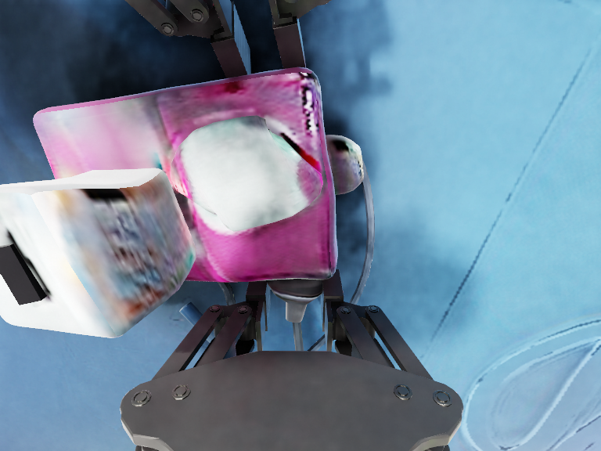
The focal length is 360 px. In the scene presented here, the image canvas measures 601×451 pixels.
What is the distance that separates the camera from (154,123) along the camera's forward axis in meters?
0.118

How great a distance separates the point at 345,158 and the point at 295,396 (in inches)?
3.24

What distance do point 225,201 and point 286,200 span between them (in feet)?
0.069

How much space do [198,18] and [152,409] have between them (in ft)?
0.358

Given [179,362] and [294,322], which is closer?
[179,362]

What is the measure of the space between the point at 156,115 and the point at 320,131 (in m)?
0.053

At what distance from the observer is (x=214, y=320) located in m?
0.129

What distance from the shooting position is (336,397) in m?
0.097

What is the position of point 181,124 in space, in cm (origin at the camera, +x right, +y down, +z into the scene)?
(-3.9, -3.3, 11.8)

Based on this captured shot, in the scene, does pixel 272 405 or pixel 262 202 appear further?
pixel 262 202

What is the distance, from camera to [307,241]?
13.2 cm

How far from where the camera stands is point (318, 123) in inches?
4.57

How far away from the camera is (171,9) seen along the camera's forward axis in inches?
4.31

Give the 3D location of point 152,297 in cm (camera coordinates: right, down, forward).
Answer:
(-3.7, 1.8, 9.2)

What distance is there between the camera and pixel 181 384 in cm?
10.0

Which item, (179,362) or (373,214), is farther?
(373,214)

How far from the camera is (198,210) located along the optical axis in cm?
12.8
